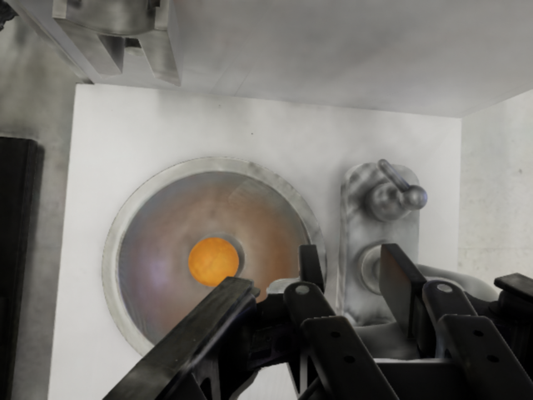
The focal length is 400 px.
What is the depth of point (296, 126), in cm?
30.9
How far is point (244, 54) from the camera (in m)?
0.23
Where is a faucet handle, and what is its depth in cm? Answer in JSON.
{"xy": [381, 208], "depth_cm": 27.6}
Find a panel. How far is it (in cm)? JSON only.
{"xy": [22, 12], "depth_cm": 19.5}
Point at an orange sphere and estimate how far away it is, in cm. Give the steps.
Location: (220, 255)
Endpoints: (190, 273), (234, 248)
Size in pixels = √((234 - 190)² + (273 - 248)²) = 51 px
Actual size ≈ 4.1 cm
Depth = focal length · actual size / size in pixels = 400 · 4.1 / 51 = 32.2 cm
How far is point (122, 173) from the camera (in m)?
0.29
